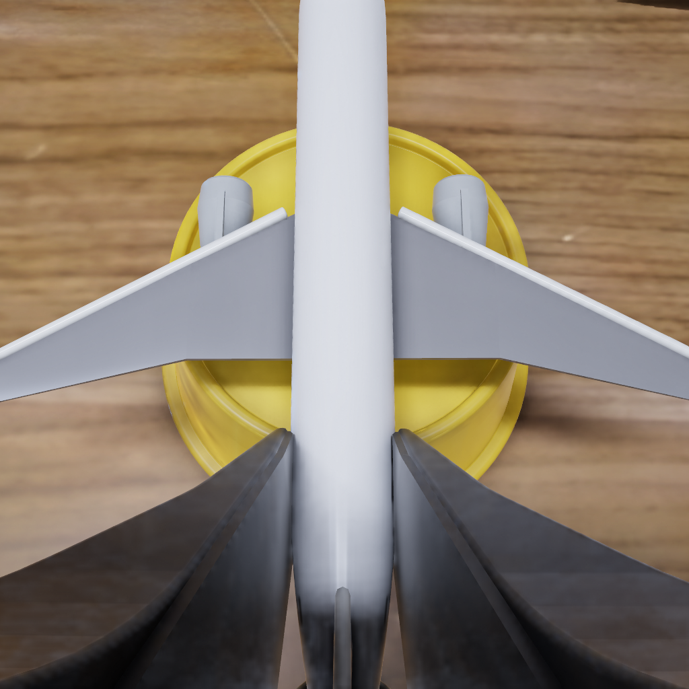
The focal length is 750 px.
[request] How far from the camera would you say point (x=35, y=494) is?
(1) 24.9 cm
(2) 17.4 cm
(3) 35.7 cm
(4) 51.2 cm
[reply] 2
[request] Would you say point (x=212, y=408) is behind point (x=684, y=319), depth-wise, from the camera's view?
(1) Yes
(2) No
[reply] 2
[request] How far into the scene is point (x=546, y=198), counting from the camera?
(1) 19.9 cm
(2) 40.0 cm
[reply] 1
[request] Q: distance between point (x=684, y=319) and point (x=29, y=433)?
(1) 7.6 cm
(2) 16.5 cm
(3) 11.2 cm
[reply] 2
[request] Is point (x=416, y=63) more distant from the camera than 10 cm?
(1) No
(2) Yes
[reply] 2
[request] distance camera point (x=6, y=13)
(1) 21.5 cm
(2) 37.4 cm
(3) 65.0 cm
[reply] 1
